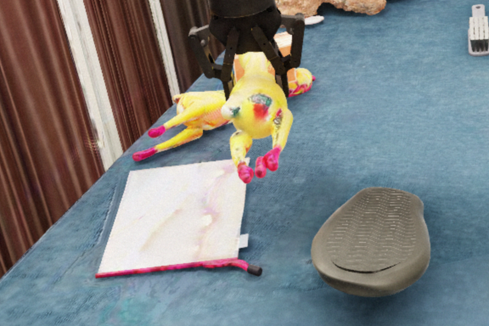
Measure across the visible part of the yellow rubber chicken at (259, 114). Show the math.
Actual span ≈ 6.3 cm
Endpoints: (232, 121), (286, 108)
Apparent span = √((286 - 232)² + (121 - 108)²) = 56 px
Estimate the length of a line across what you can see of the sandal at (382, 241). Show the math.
Actual span ≈ 12.1 cm
Endpoints: (312, 241), (429, 241)
Apparent span = 429 - 312 = 117 px
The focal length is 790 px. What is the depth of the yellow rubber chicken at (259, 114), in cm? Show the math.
Distance = focal length × actual span / apparent span = 790 × 6.3 / 56 = 88.9 cm
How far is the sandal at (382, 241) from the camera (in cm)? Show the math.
Distance = focal length × actual span / apparent span = 790 × 12.1 / 117 = 81.7 cm
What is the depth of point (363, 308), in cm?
82.9
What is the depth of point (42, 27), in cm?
128.4
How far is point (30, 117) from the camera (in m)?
1.30
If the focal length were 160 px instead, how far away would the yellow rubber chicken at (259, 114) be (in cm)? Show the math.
Distance = focal length × actual span / apparent span = 160 × 6.3 / 56 = 18.0 cm
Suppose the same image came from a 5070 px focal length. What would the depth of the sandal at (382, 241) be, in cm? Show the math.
Distance = focal length × actual span / apparent span = 5070 × 12.1 / 117 = 524.3 cm
